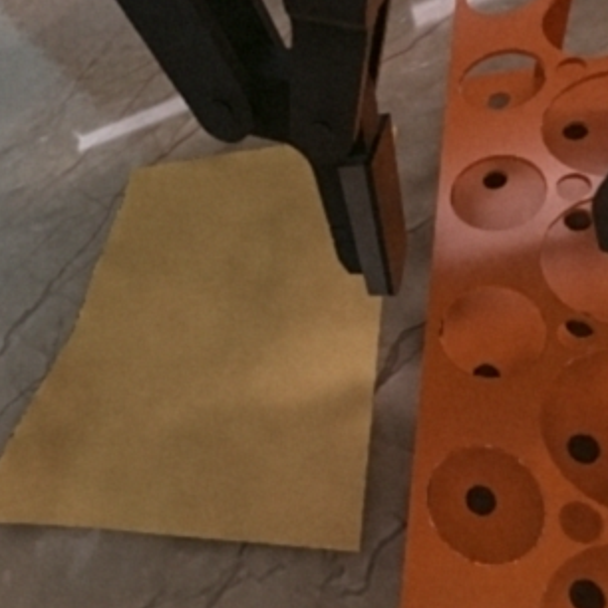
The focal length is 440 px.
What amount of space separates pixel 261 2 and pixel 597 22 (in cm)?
16.2

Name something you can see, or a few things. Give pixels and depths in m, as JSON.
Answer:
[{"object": "yellow cloth", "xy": [243, 271], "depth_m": 0.188}]

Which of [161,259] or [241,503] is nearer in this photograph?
[241,503]

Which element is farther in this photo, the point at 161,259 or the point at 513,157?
the point at 161,259

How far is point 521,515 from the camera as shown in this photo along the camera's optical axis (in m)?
0.11

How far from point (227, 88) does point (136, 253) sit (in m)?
0.15

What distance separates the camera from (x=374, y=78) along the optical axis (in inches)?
3.53

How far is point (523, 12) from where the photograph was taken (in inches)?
4.87

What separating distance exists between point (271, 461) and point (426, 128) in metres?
0.15

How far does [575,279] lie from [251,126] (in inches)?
4.19

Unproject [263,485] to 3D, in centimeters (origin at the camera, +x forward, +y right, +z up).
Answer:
(14.7, -1.3, -6.3)

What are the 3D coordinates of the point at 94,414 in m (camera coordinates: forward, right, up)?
(0.186, -0.088, -0.048)

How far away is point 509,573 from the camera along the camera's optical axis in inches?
2.93

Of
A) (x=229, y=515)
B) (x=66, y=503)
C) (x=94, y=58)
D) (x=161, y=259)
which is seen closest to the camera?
(x=229, y=515)

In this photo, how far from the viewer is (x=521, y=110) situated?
11.2 centimetres

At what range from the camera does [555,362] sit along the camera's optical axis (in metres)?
0.09

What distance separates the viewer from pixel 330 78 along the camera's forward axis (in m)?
0.07

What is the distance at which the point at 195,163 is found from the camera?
0.23 meters
